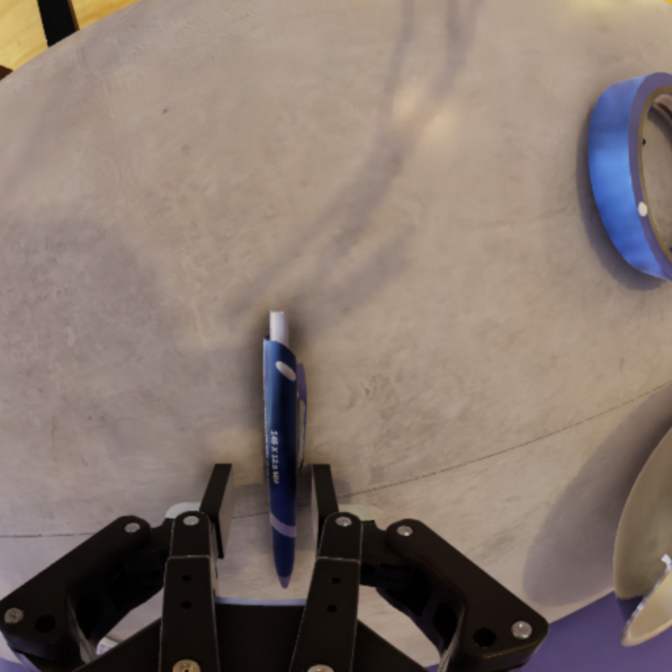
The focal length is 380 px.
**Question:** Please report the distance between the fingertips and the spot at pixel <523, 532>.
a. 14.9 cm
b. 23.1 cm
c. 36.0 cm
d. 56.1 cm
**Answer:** a.

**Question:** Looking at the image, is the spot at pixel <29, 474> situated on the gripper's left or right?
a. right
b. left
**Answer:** b.

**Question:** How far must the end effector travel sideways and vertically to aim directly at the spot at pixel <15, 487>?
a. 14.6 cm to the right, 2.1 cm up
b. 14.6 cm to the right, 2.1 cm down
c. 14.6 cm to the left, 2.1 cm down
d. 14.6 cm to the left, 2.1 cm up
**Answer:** c.

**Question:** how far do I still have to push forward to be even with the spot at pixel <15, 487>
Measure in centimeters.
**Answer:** 0.7 cm

